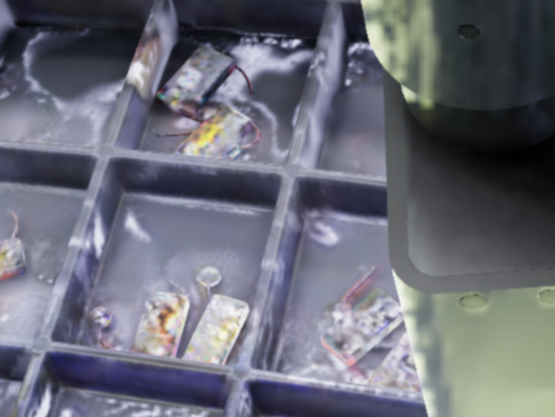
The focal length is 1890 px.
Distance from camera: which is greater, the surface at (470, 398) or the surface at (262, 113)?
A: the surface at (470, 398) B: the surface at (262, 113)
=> B: the surface at (262, 113)
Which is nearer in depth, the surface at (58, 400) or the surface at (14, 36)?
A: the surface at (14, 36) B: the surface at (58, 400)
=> B: the surface at (58, 400)
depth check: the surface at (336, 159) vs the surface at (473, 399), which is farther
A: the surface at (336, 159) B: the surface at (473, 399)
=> A: the surface at (336, 159)
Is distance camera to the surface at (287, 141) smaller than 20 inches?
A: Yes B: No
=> B: No
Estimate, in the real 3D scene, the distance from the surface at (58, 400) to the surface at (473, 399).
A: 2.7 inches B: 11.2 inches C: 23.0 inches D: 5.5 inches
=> B: 11.2 inches
